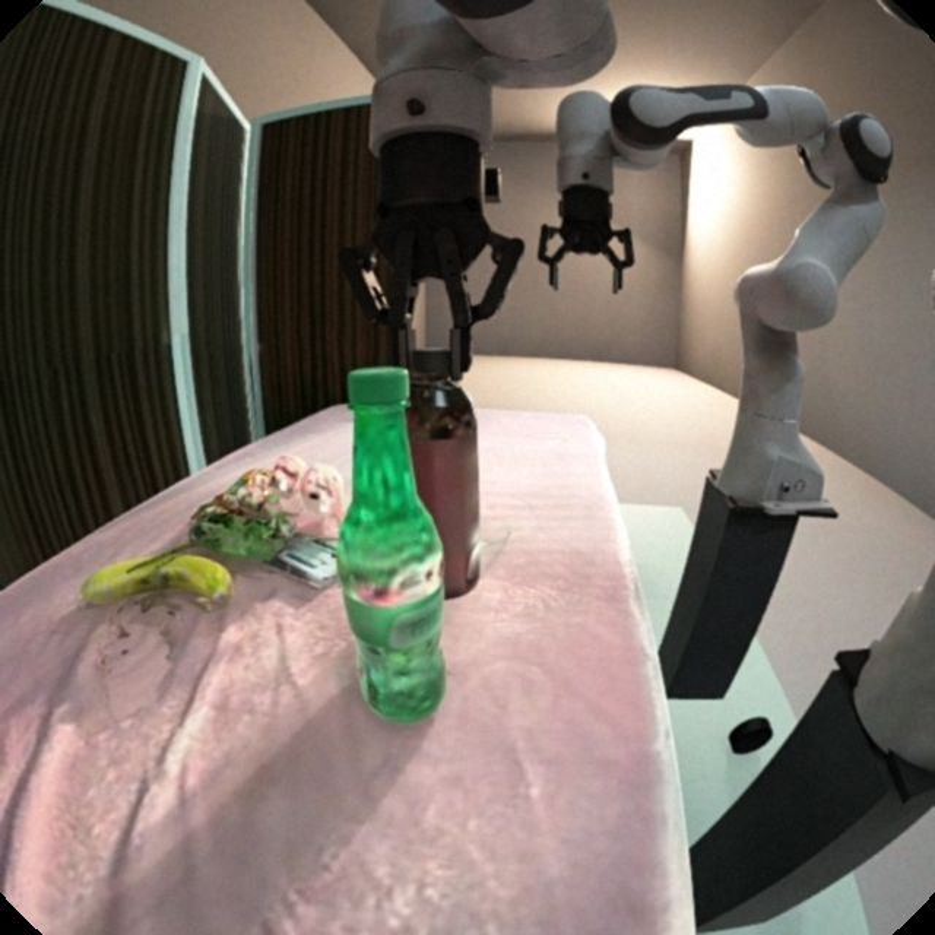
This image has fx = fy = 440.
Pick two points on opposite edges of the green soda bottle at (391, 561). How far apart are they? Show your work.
Real size ~ 6.0 cm
Edge pixels: (336, 563), (443, 560)
Size in the image = sqrt((443 - 336)**2 + (563 - 560)**2) = 107 px
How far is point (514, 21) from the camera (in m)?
0.15
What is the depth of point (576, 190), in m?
0.53
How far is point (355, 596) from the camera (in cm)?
22.4
